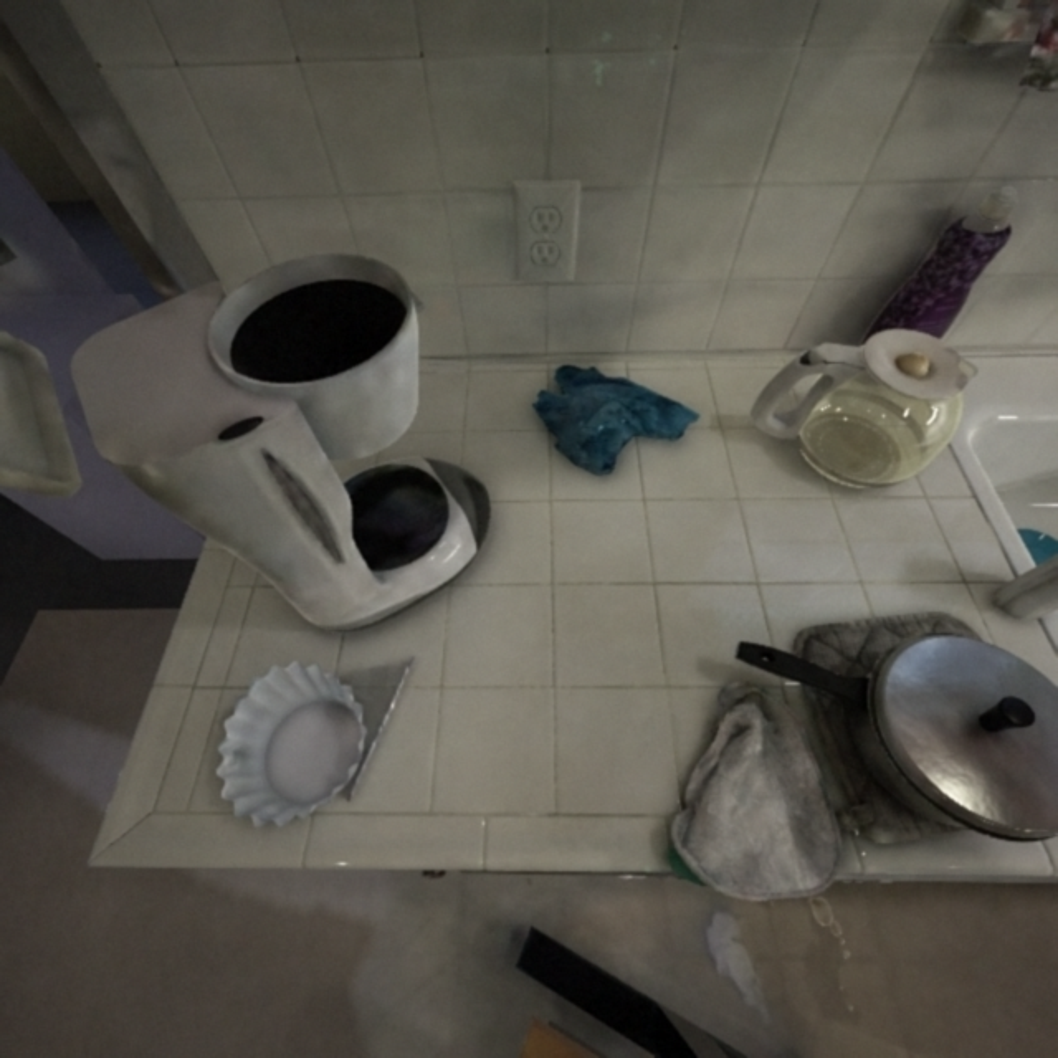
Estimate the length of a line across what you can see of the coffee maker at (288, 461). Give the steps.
Real size ≈ 31.6 cm
Opposite edges: (231, 292), (346, 632)
Size in the image = √((346 − 231)² + (632 − 292)²) = 359 px
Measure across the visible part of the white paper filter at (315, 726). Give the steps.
Real size ≈ 12.5 cm
Opposite edges: (313, 664), (319, 803)
Size in the image = √((319 − 313)² + (803 − 664)²) = 139 px
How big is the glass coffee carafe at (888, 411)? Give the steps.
Real size ≈ 17.5 cm
Opposite edges: (805, 351), (941, 449)
Size in the image = √((941 − 805)² + (449 − 351)²) = 168 px
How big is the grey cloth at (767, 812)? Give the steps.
Real size ≈ 15.5 cm
Opposite edges: (736, 898), (800, 722)
Size in the image = √((800 − 736)² + (898 − 722)²) = 187 px
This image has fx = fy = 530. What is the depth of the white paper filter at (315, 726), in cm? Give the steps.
Distance from the camera = focal length × real size ÷ size in the image = 530 × 12.5 ÷ 139 = 47.7 cm
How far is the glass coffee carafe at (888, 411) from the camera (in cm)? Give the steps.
Distance from the camera = focal length × real size ÷ size in the image = 530 × 17.5 ÷ 168 = 55.2 cm
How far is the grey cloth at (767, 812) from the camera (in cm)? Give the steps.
Distance from the camera = focal length × real size ÷ size in the image = 530 × 15.5 ÷ 187 = 43.9 cm
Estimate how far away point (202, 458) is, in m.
0.316
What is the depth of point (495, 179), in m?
0.567
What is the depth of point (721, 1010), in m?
1.088
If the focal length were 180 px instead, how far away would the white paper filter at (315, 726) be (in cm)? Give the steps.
Distance from the camera = focal length × real size ÷ size in the image = 180 × 12.5 ÷ 139 = 16.2 cm
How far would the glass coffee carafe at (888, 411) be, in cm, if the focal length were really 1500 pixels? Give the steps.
Distance from the camera = focal length × real size ÷ size in the image = 1500 × 17.5 ÷ 168 = 156.2 cm
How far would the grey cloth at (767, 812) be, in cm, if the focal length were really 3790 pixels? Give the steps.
Distance from the camera = focal length × real size ÷ size in the image = 3790 × 15.5 ÷ 187 = 314.1 cm
